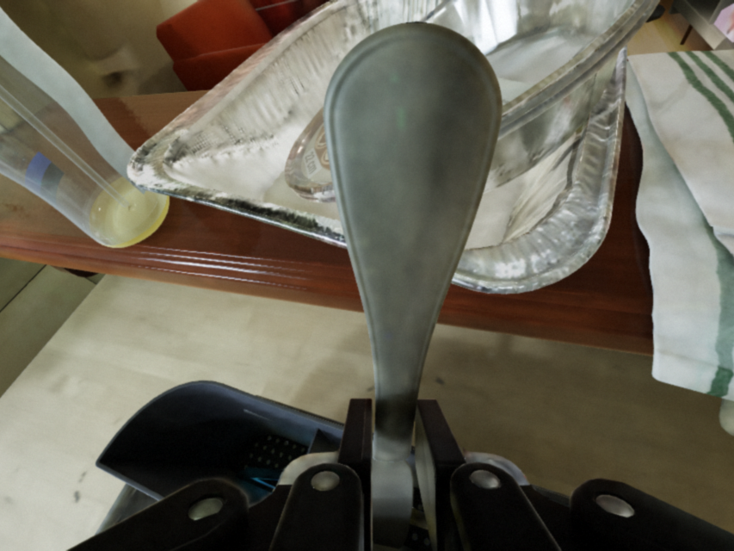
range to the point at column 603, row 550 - 4.3 cm.
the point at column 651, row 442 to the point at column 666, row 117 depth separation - 4.6 cm.
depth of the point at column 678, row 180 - 18.1 cm.
